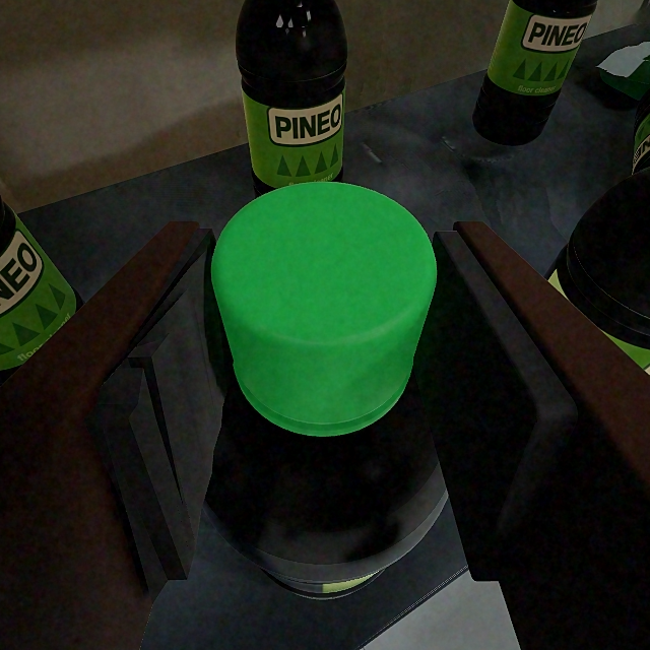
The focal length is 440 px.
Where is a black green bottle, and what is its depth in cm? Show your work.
Location: (534, 82)
Endpoints: (492, 53), (565, 78)
Span in the image = sqrt((565 - 492)^2 + (78 - 53)^2) = 77 px
Real span ≈ 6.5 cm
Depth = focal length * real span / span in the image = 440 * 6.5 / 77 = 37.1 cm
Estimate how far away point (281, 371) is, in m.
0.052
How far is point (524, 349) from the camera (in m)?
0.038
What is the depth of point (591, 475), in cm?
3.0
